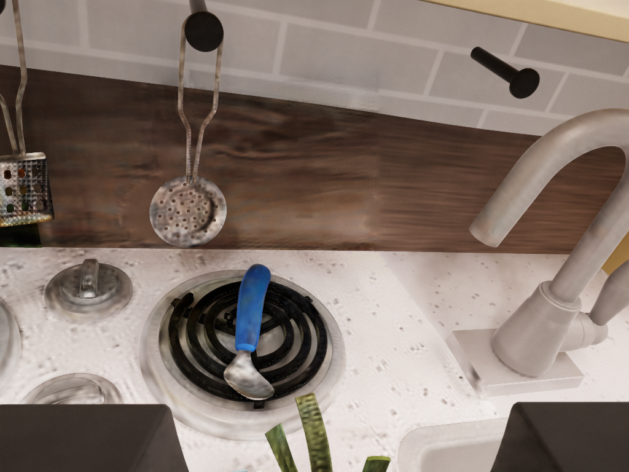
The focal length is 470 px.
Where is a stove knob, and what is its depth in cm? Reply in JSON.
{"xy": [78, 286], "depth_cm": 31.1}
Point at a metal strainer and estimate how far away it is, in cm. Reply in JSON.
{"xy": [160, 209], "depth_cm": 28.7}
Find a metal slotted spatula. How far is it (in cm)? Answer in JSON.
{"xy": [11, 219], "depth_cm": 27.2}
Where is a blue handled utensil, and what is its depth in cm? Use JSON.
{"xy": [247, 308], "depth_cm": 29.8}
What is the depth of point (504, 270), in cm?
46.1
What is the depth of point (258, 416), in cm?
26.5
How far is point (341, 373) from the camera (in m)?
0.30
